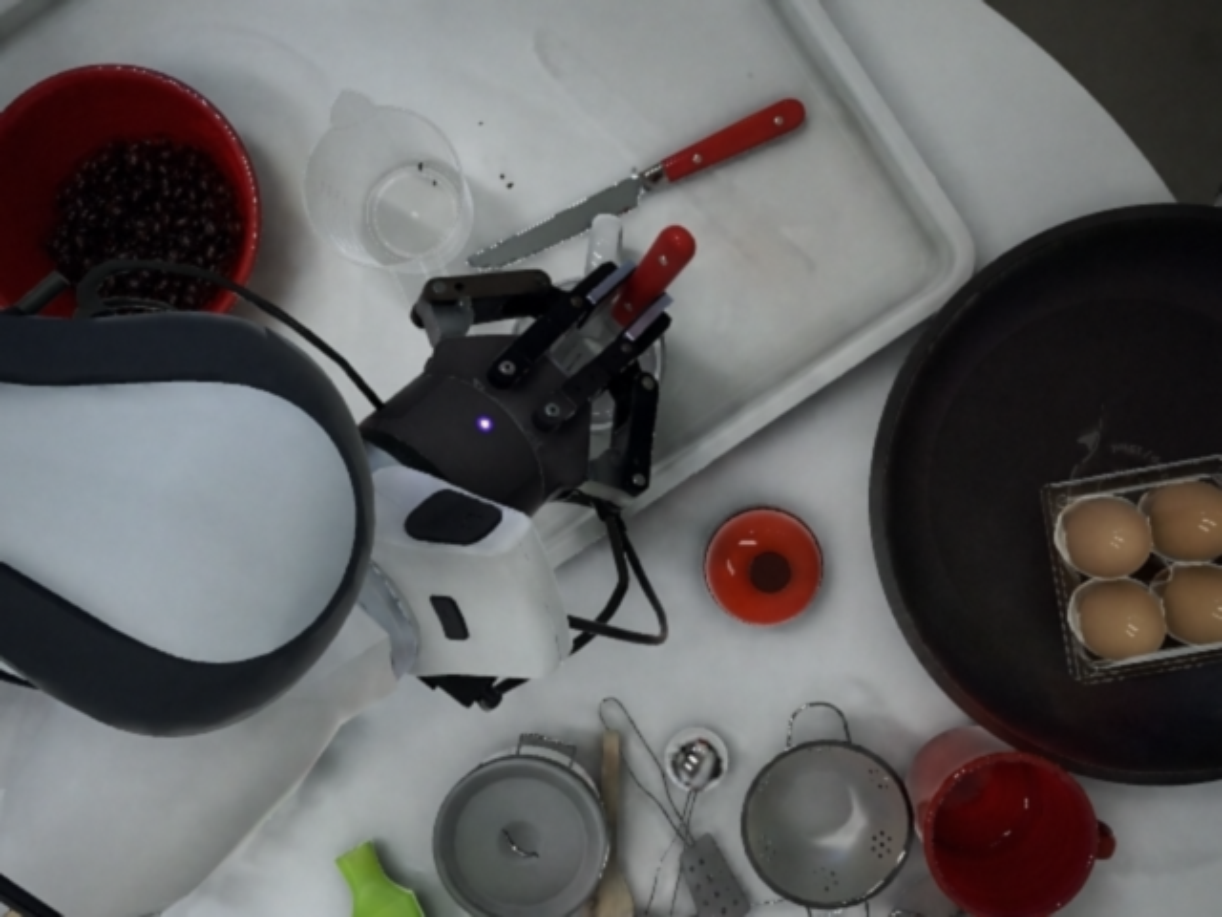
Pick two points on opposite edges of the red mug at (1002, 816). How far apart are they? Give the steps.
True size ~ 8.7 cm
Opposite edges: (937, 882), (1055, 764)
Size in pixels = sqrt((1055 - 937)**2 + (882 - 764)**2) = 167 px
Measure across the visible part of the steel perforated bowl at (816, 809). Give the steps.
True size ~ 9.7 cm
Opposite edges: (761, 768), (903, 868)
Size in pixels = sqrt((903 - 761)**2 + (868 - 768)**2) = 174 px
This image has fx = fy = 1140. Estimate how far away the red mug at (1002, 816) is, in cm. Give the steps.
Depth = focal length * true size / size in pixels = 1140 * 8.7 / 167 = 59.4 cm
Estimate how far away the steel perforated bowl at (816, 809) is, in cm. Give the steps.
Depth = focal length * true size / size in pixels = 1140 * 9.7 / 174 = 63.6 cm
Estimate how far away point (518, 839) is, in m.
0.65
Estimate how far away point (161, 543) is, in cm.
24.4
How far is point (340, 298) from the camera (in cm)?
67.1
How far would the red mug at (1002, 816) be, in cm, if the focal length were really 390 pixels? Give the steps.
Depth = focal length * true size / size in pixels = 390 * 8.7 / 167 = 20.3 cm
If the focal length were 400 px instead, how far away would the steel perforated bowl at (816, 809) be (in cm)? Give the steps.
Depth = focal length * true size / size in pixels = 400 * 9.7 / 174 = 22.3 cm
